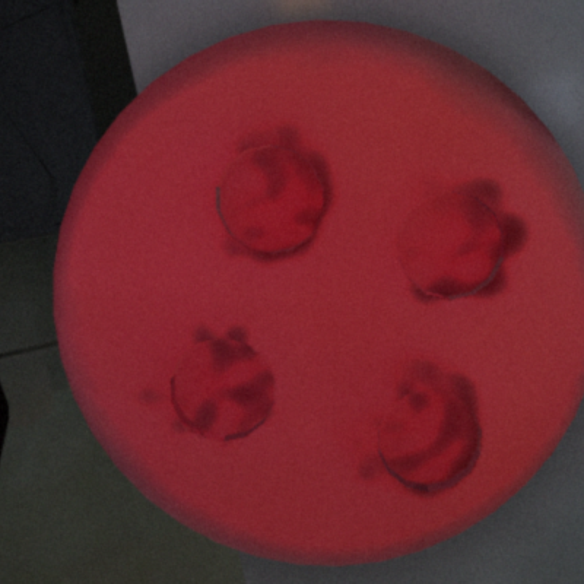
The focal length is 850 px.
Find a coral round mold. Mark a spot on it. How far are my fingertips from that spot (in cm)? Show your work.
Where the fingertips would meet: pixel (340, 368), depth: about 10.9 cm
Coral round mold: pixel (275, 314), depth: about 12.0 cm
Ahead = object depth - fingertip depth = 12.0 - 10.9 = 1.1 cm
Right of the fingertips: about -0.9 cm
Down from the fingertips: about -0.7 cm
Distance = sqrt(ahead^2 + right^2 + down^2) = sqrt(1.1^2 + (-0.9)^2 + (-0.7)^2) = 1.6 cm
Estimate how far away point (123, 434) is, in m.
0.122
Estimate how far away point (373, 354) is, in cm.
12.1
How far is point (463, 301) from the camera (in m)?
0.120
